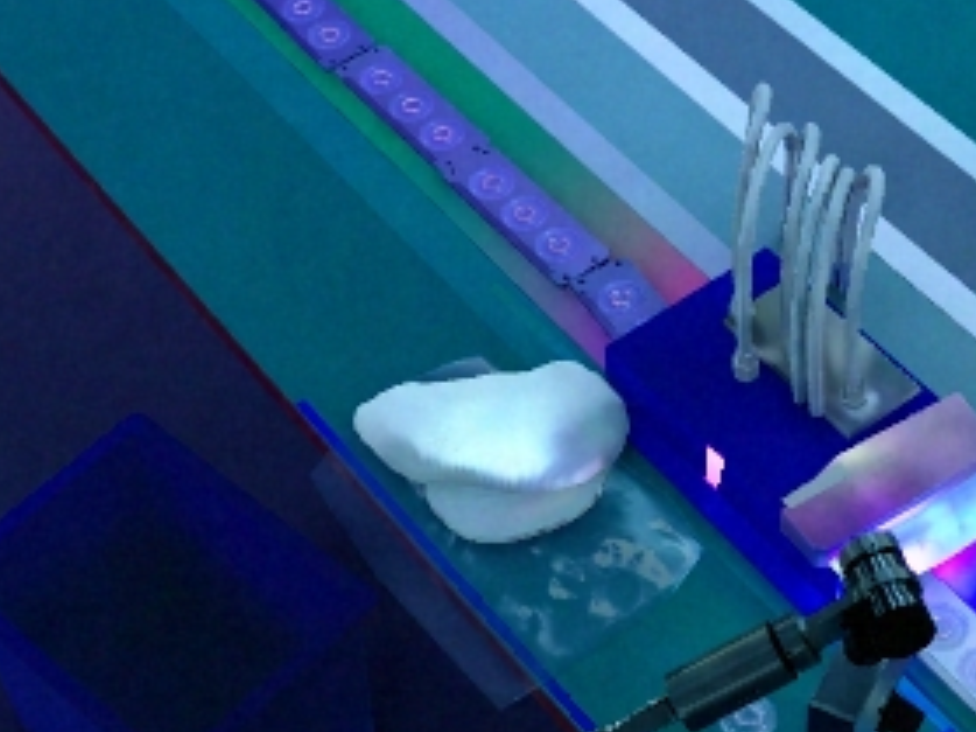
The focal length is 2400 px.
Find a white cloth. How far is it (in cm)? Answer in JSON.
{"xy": [505, 481], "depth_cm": 242.9}
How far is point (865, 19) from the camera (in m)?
2.929
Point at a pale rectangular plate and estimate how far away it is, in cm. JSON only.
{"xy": [960, 628], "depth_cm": 230.7}
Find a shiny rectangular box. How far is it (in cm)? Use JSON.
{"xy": [781, 513], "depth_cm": 230.7}
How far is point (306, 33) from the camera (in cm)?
294.3
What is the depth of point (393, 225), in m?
2.719
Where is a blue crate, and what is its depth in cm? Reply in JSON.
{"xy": [145, 653], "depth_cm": 321.4}
